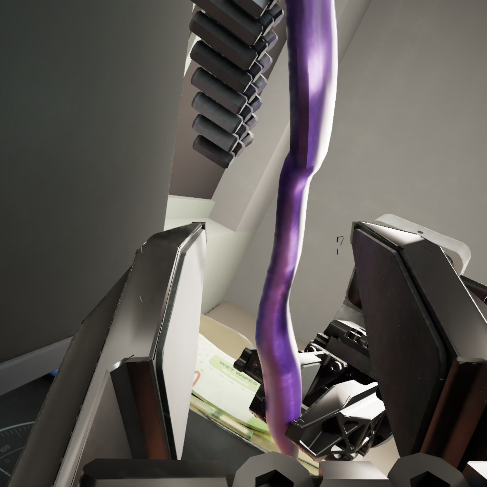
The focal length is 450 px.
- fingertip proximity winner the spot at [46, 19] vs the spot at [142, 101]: the spot at [46, 19]
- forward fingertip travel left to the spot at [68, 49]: 19.3 centimeters
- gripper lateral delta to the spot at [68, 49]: left: 11.6 centimeters
